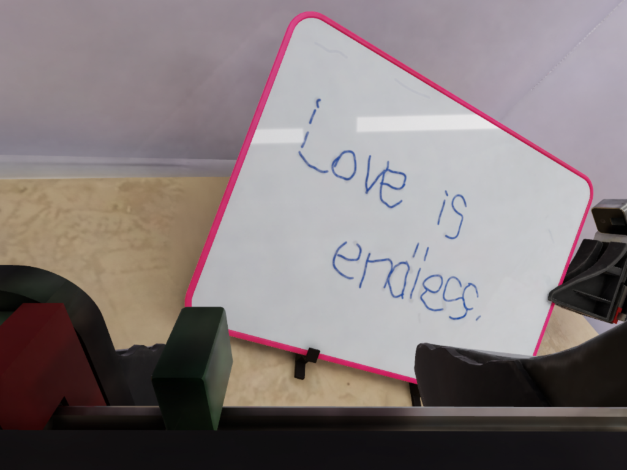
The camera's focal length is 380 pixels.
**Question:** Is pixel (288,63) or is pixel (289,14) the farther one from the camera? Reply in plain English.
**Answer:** My answer is pixel (289,14).

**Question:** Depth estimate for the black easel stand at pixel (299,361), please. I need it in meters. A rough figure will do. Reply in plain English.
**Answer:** It's about 0.39 metres away.

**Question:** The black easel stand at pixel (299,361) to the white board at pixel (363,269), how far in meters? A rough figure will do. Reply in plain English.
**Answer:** About 0.11 metres, straight-line.

